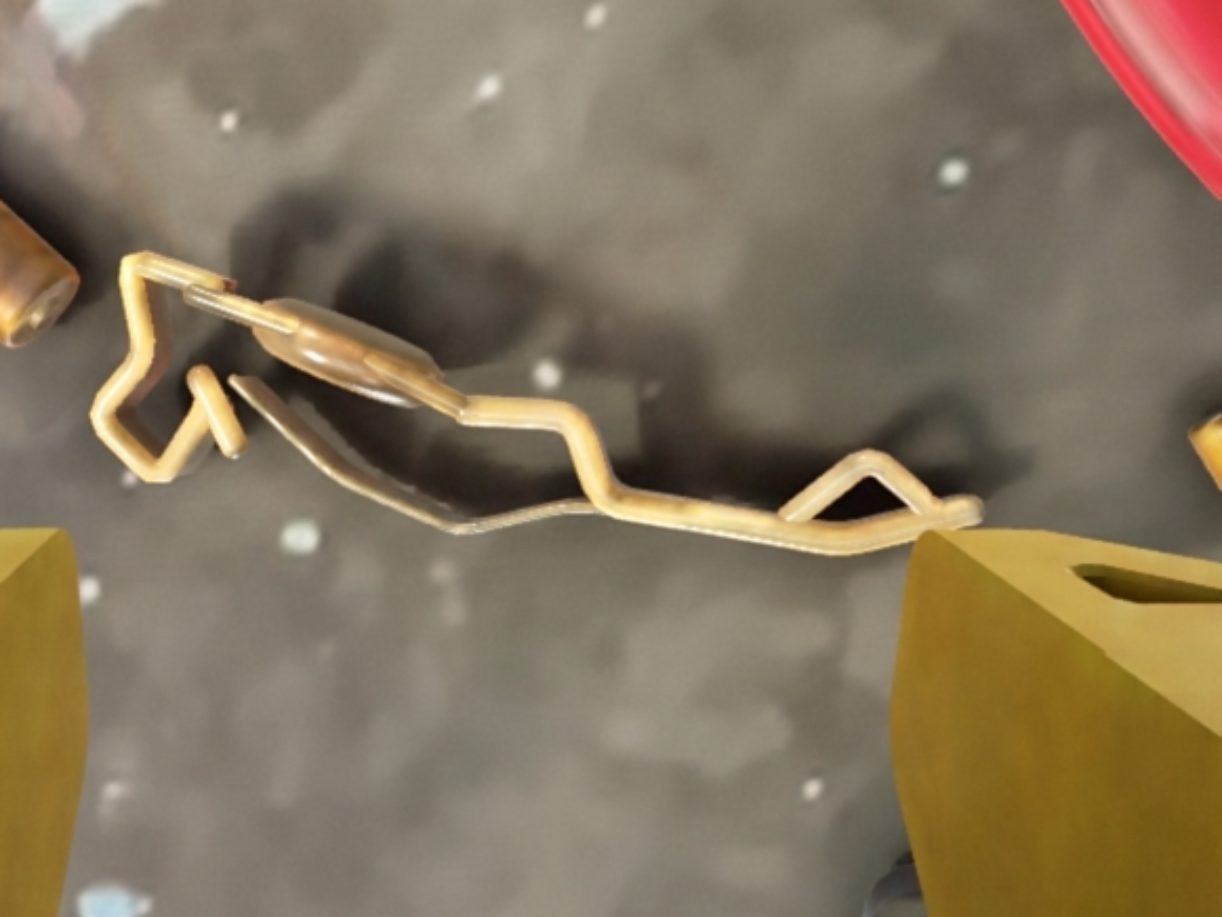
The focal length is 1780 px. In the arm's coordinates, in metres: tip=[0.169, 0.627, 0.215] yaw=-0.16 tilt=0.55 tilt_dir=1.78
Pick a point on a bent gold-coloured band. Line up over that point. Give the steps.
Bent gold-coloured band: pixel (329, 341)
Where the gripper would land: (681, 450)
Offset right in the image ≈ -0.041 m
Offset up in the image ≈ 0.015 m
Image right, in the arm's axes = (cos(yaw), sin(yaw)) = (cos(-0.16), sin(-0.16)) = (0.987, -0.159)
Image up, in the arm's axes = (-sin(yaw), cos(yaw)) = (0.159, 0.987)
Move = offset right × image right + offset up × image up = -0.041 × (0.987, -0.159) + 0.015 × (0.159, 0.987) = (-0.038, 0.021) m
Target = tip + move = (0.169, 0.627) + (-0.038, 0.021) = (0.131, 0.648) m
Length of the move = √((-0.038)² + 0.021²) = 0.043 m
Lined up before moving (within 0.02 m)? 0.043 ≥ 0.02, so no
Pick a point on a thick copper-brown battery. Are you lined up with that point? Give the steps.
Thick copper-brown battery: pixel (9, 289)
Where the gripper would land: (681, 450)
Offset right in the image ≈ -0.089 m
Offset up in the image ≈ 0.021 m
Image right, in the arm's axes = (cos(yaw), sin(yaw)) = (cos(-0.16), sin(-0.16)) = (0.987, -0.159)
Image up, in the arm's axes = (-sin(yaw), cos(yaw)) = (0.159, 0.987)
Move = offset right × image right + offset up × image up = -0.089 × (0.987, -0.159) + 0.021 × (0.159, 0.987) = (-0.085, 0.035) m
Target = tip + move = (0.169, 0.627) + (-0.085, 0.035) = (0.084, 0.662) m
Length of the move = √((-0.085)² + 0.035²) = 0.092 m
Lined up (within 0.02 m)? 0.092 ≥ 0.02, so no
